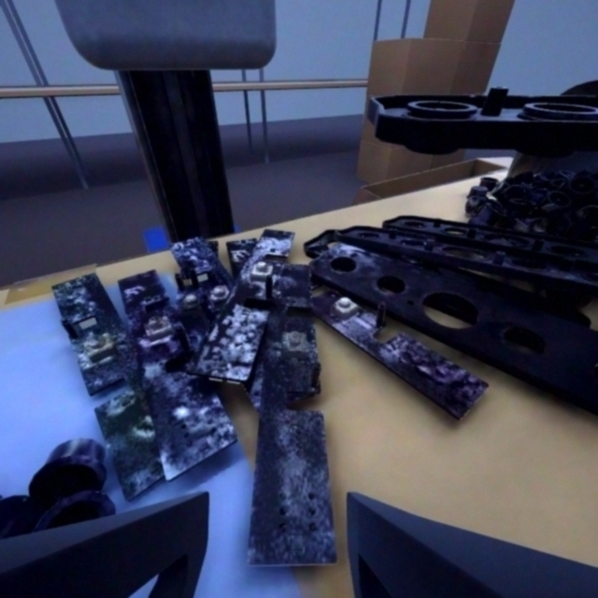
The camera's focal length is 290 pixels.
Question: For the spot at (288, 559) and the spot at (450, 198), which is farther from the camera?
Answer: spot at (450, 198)

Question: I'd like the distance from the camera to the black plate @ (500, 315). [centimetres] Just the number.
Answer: 15.8

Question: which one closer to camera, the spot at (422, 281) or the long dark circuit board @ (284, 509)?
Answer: long dark circuit board @ (284, 509)

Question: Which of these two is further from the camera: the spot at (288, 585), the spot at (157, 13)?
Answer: spot at (157, 13)

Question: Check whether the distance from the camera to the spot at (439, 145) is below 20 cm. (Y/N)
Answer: Y

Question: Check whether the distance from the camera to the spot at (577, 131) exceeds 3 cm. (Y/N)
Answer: Y

